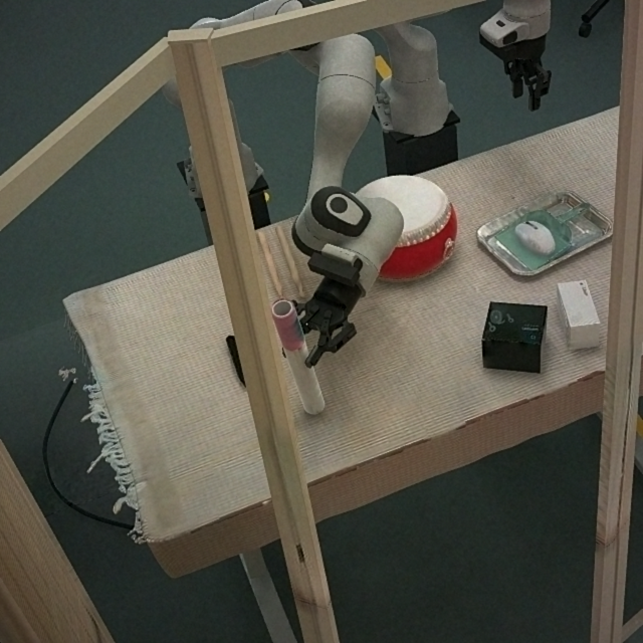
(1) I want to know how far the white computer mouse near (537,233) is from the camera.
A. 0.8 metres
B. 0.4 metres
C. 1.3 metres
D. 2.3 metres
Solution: D
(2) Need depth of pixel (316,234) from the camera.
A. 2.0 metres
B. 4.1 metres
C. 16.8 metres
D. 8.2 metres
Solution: A
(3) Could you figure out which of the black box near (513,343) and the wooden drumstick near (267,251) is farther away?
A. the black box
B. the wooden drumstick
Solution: B
